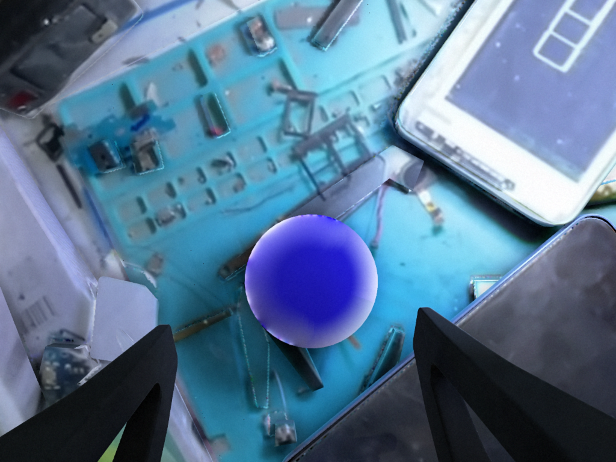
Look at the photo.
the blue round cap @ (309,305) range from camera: 15.6 cm
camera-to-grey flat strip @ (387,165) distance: 17.1 cm
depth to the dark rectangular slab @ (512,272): 15.9 cm
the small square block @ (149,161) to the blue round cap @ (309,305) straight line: 9.0 cm
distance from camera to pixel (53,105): 18.4 cm
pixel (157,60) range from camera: 18.1 cm
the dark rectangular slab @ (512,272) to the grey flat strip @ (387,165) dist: 6.2 cm
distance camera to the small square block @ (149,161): 17.6 cm
